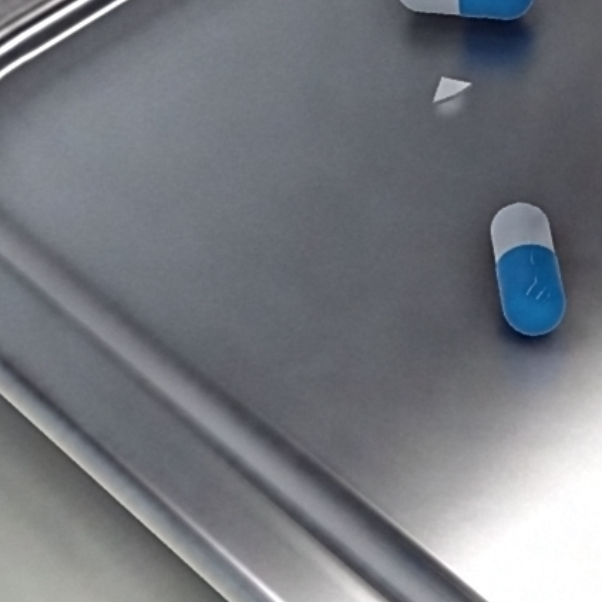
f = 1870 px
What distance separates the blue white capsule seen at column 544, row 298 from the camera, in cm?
Approximately 22.0 cm
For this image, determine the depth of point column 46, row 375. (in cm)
Approximately 19.8 cm
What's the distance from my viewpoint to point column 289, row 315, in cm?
Approximately 23.2 cm
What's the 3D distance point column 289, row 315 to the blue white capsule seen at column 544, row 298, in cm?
Approximately 3.3 cm
